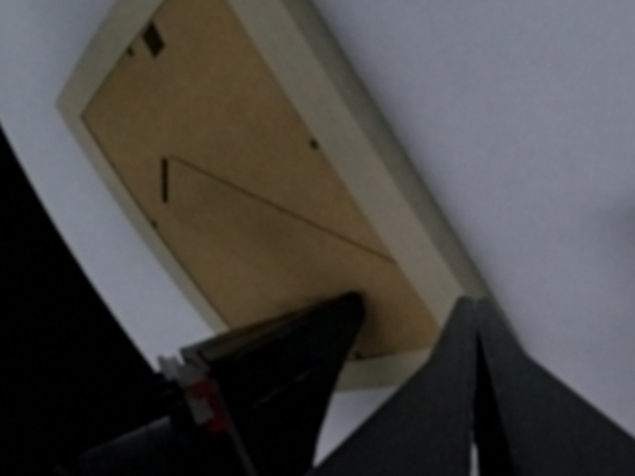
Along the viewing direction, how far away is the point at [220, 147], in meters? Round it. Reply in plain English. Somewhere near 0.25 metres.
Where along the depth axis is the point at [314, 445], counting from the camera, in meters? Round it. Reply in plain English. Its depth is about 0.22 metres.
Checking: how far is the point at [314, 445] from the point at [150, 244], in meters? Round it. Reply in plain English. My estimate is 0.18 metres.
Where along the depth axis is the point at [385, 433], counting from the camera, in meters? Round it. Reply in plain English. 0.06 metres from the camera.
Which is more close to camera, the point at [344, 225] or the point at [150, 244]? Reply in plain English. The closer one is the point at [344, 225].
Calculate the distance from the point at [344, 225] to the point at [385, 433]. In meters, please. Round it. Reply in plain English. Close to 0.18 metres.
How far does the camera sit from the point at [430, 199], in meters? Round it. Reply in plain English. Depth: 0.22 metres.
